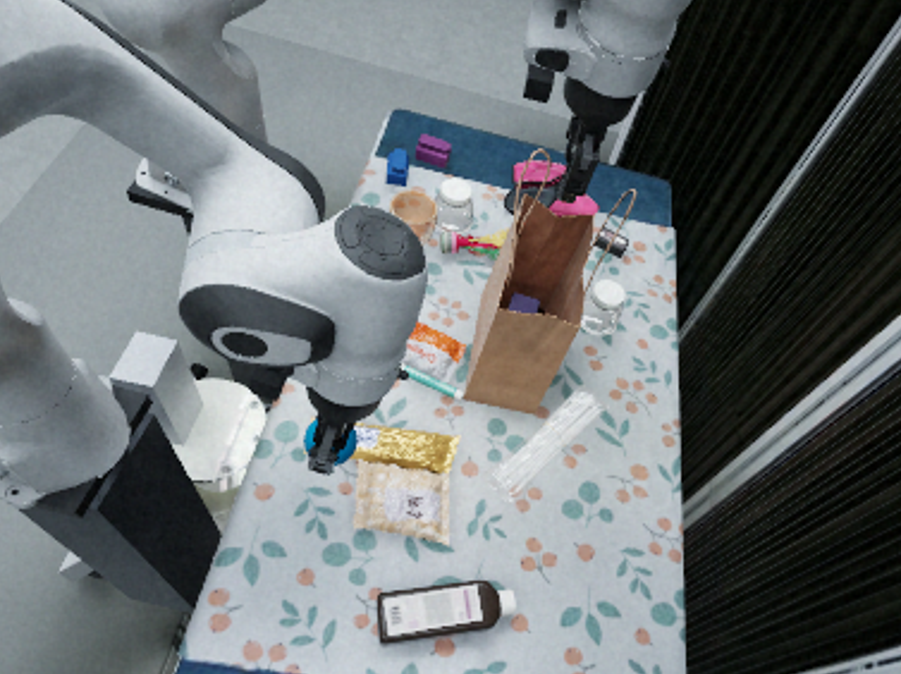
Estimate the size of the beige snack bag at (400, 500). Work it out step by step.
True size: about 12.5 cm
Edge pixels: (356, 492), (448, 509)
Size in the image = sqrt((448 - 356)^2 + (509 - 492)^2) = 94 px
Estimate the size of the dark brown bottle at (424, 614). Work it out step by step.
True size: about 15.0 cm
Edge pixels: (377, 621), (501, 603)
Size in the image = sqrt((501 - 377)^2 + (621 - 603)^2) = 125 px
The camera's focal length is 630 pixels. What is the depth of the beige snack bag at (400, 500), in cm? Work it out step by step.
Distance = focal length * true size / size in the image = 630 * 12.5 / 94 = 83.8 cm
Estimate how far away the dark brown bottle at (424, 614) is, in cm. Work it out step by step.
Distance = focal length * true size / size in the image = 630 * 15.0 / 125 = 75.6 cm
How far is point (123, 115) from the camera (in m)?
0.426
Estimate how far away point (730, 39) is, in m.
1.169
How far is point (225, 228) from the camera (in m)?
0.460
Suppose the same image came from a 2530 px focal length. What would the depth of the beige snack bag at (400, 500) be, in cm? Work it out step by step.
Distance = focal length * true size / size in the image = 2530 * 12.5 / 94 = 336.4 cm
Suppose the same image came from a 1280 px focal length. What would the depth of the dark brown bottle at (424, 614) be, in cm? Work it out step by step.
Distance = focal length * true size / size in the image = 1280 * 15.0 / 125 = 153.6 cm
